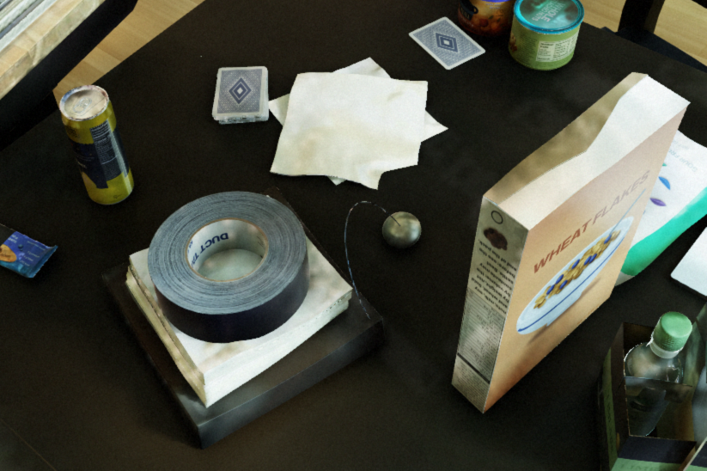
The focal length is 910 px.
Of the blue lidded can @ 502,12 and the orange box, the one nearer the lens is the orange box.
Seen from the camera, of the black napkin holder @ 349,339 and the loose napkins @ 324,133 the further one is the loose napkins.
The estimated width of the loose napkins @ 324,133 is 16.9 cm.
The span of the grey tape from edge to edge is 15.0 cm.
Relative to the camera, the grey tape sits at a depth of 83.8 cm.
